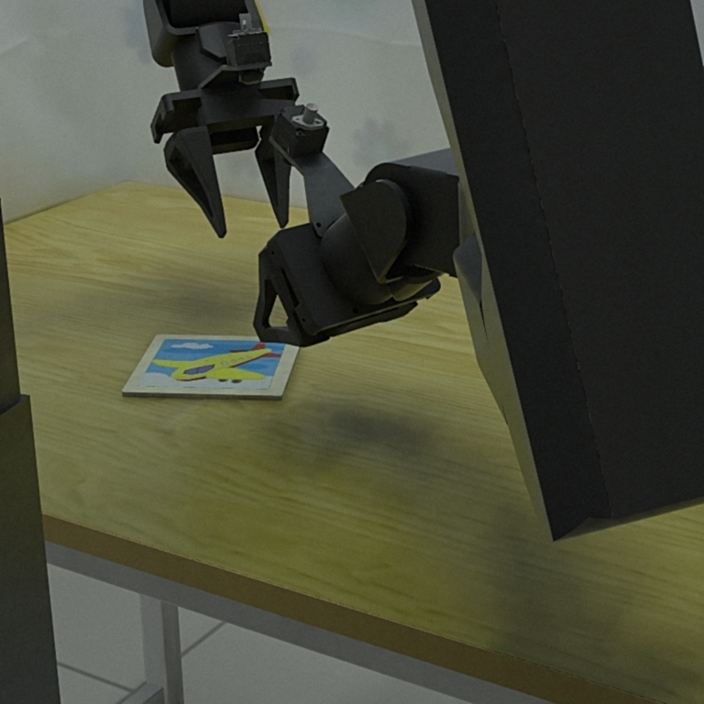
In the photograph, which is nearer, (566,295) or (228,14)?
(566,295)

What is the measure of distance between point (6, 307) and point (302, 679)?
1502 mm

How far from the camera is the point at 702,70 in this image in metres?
0.51

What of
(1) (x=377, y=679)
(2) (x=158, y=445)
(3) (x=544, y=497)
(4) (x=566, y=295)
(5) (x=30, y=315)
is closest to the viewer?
(4) (x=566, y=295)

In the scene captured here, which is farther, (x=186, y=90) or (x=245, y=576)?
(x=186, y=90)

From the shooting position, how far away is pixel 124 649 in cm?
209.0

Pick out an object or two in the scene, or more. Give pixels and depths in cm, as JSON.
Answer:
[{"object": "airplane puzzle board", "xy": [193, 392], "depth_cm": 101.7}]

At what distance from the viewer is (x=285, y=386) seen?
1027 mm

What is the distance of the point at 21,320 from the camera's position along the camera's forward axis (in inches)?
46.01

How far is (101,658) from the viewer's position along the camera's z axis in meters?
2.07

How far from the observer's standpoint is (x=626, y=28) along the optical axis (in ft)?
1.64

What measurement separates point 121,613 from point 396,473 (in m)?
1.35

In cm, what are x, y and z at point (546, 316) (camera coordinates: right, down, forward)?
(6.8, -1.2, 52.6)

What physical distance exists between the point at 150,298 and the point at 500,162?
0.73 metres

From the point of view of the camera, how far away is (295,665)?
2.04 metres

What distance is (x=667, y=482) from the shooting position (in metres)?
0.54

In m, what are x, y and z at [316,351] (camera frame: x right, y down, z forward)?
(-0.026, 0.000, 1.097)

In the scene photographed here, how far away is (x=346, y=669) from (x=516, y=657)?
4.422ft
